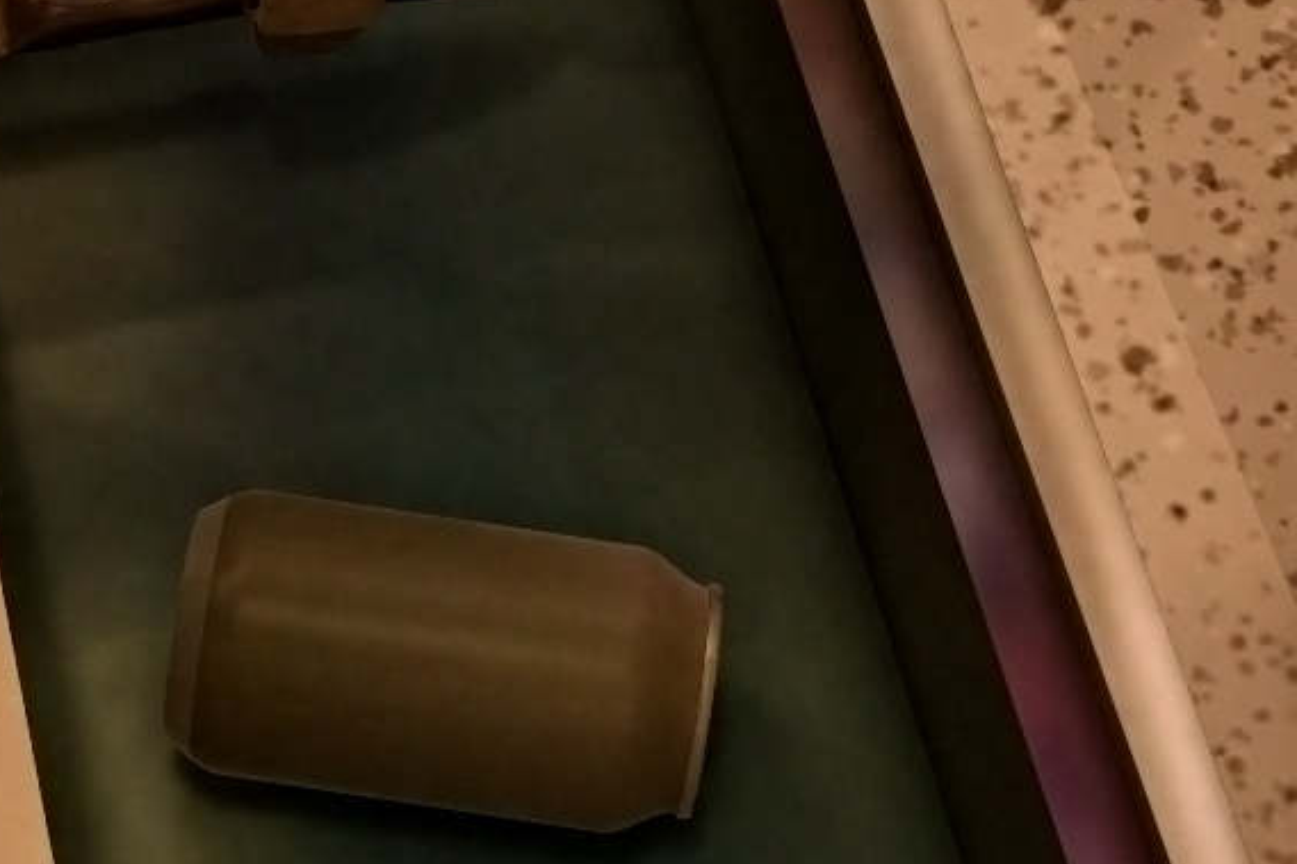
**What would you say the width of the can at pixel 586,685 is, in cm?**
6.5 cm

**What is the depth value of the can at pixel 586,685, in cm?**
85.3 cm

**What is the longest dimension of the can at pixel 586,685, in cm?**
12.2 cm

